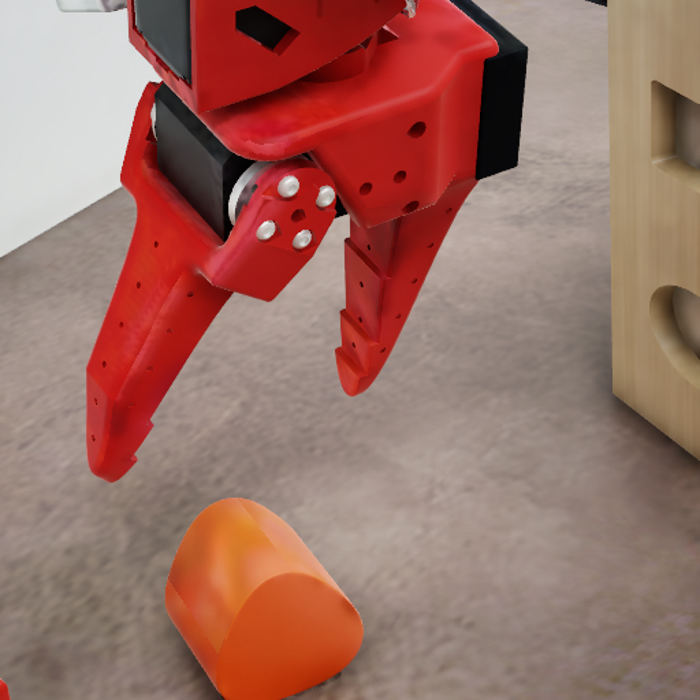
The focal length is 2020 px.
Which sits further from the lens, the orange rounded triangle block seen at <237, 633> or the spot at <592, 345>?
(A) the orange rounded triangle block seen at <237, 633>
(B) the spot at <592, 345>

(B)

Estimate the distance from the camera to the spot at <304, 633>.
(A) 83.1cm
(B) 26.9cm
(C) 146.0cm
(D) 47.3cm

(D)

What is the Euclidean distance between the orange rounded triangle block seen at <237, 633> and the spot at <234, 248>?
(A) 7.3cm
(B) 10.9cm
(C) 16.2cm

(B)

